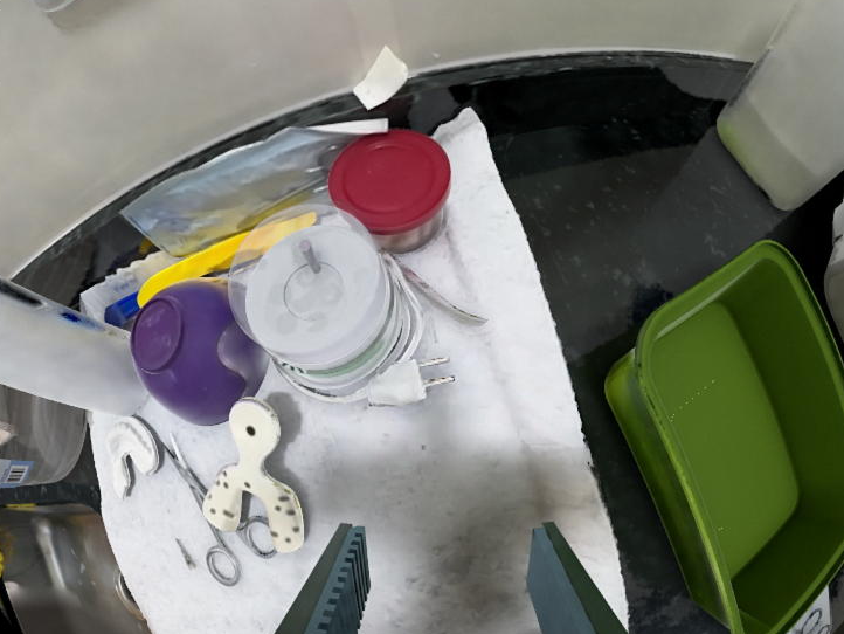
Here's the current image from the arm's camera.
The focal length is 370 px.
Judging by the wrist camera, the tool tip reaches alignment with the round container at pixel (408,386) by moving up.
The photo places the round container at pixel (408,386) at a depth of 21 centimeters.
The approach-axis offset between the TCP and the green plastic box at pixel (717,377) is 11 centimeters.
In the pointing direction, the distance still to close between the jaws and the cream y-shaped holder at pixel (225,490) is 9 centimeters.
The in-plane displacement between the gripper axis and the green plastic box at pixel (717,377) amounts to 19 centimeters right and 3 centimeters up.
The camera sees pixel (83,293) at a depth of 22 centimeters.
From the end effector fingertips to pixel (777,387) it is 26 centimeters.
Horizontally, the cream y-shaped holder at pixel (225,490) is offset from the gripper to the left.
